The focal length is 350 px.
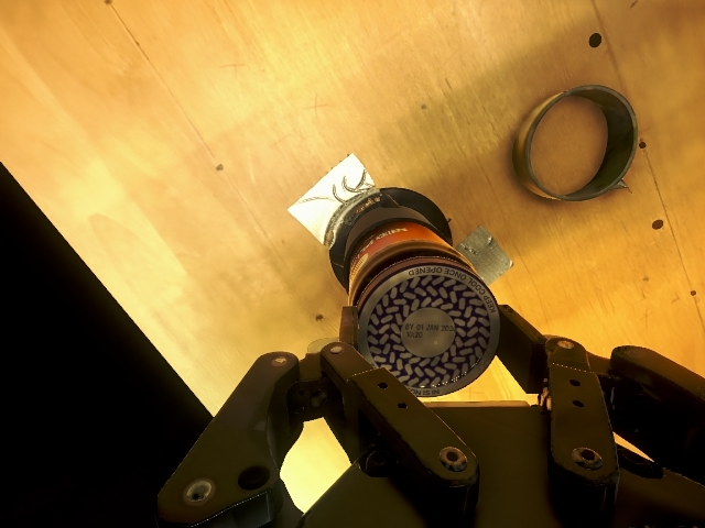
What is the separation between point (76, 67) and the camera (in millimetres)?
264

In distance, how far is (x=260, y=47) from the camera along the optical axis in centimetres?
26.1

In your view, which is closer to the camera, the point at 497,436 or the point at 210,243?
the point at 497,436

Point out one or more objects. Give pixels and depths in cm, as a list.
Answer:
- tape roll [617, 139]: 27.0 cm
- black holder [418, 205]: 28.7 cm

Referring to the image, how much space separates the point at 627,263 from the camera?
0.31 m

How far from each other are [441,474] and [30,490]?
524mm

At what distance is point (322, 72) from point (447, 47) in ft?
0.31

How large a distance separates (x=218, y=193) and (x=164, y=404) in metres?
0.48

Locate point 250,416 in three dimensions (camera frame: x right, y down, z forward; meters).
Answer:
(-0.025, 0.038, 0.088)

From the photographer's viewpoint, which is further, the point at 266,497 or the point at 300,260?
the point at 300,260

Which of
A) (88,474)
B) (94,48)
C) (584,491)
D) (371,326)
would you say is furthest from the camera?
(88,474)

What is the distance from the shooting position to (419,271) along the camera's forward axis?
14.6 cm

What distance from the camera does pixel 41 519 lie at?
37.7 centimetres

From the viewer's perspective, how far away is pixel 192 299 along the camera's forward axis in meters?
0.32

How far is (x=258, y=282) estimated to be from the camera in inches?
12.27

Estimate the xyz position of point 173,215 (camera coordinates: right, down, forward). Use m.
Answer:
(-0.151, -0.041, 0.295)

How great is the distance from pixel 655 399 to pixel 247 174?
278 millimetres

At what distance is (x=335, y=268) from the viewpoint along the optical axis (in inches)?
12.03
